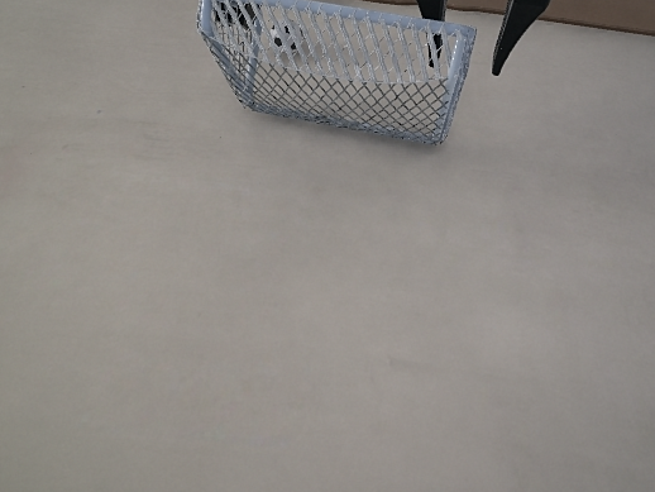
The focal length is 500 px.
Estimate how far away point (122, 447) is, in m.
0.30
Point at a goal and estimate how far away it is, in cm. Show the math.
Position in the image: (458, 56)
Endpoints: (206, 44), (462, 87)
Span in pixels = √((462 - 206)² + (87 - 44)²) = 260 px
Actual span ≈ 18.8 cm
Depth = focal length · actual span / span in pixels = 500 · 18.8 / 260 = 36.2 cm
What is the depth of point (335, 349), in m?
0.34
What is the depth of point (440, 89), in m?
0.52
